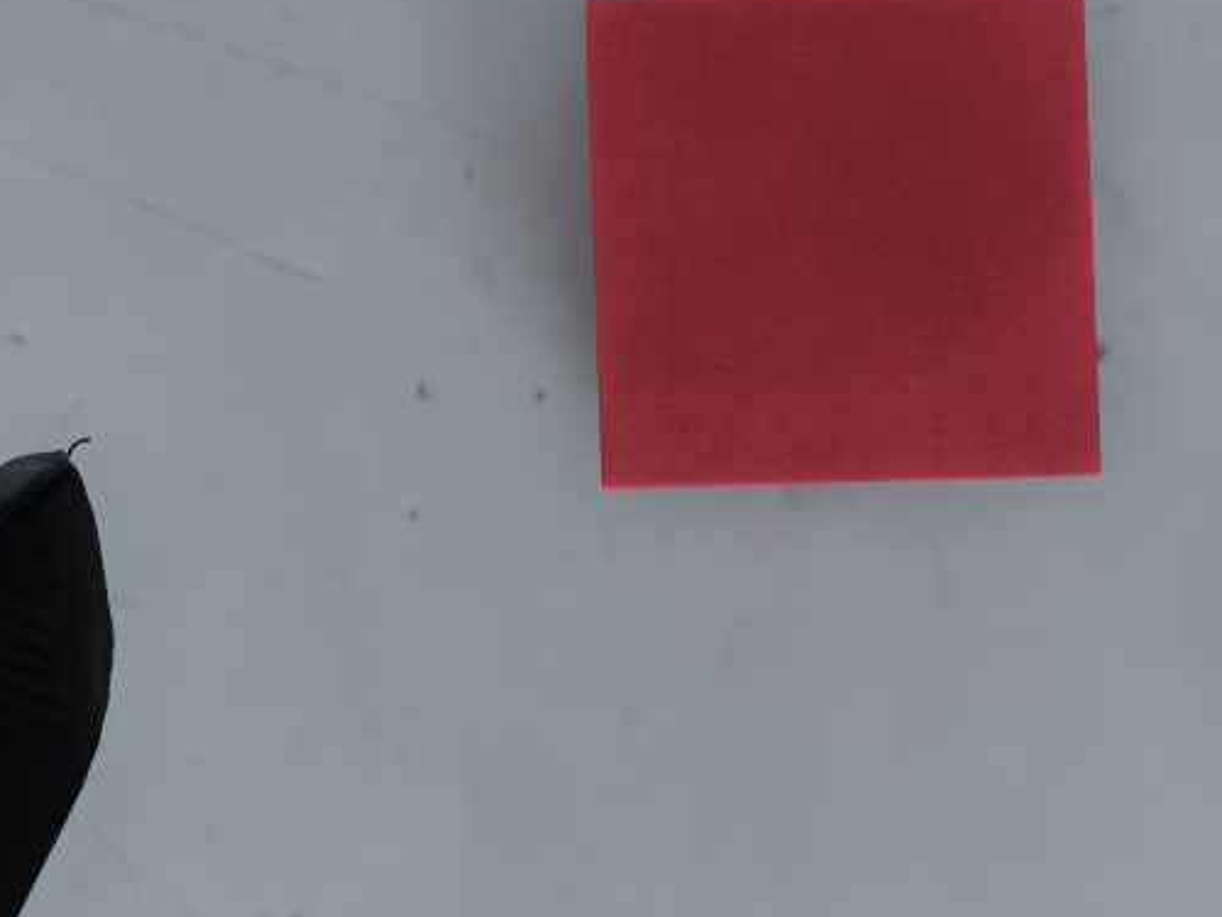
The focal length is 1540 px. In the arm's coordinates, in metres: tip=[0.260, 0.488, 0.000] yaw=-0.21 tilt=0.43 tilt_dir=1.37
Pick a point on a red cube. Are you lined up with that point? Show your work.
Red cube: at (927, 292)
Where the gripper would land: (669, 440)
Offset right in the image ≈ 0.026 m
Offset up in the image ≈ 0.021 m
Image right, in the arm's axes = (cos(yaw), sin(yaw)) = (cos(-0.21), sin(-0.21)) = (0.978, -0.208)
Image up, in the arm's axes = (-sin(yaw), cos(yaw)) = (0.208, 0.978)
Move = offset right × image right + offset up × image up = 0.026 × (0.978, -0.208) + 0.021 × (0.208, 0.978) = (0.030, 0.015) m
Goal = tip + move = (0.260, 0.488) + (0.030, 0.015) = (0.290, 0.503) m
Length of the move = √(0.030² + 0.015²) = 0.034 m
Lined up (within 0.02 m)? 0.034 ≥ 0.02, so no
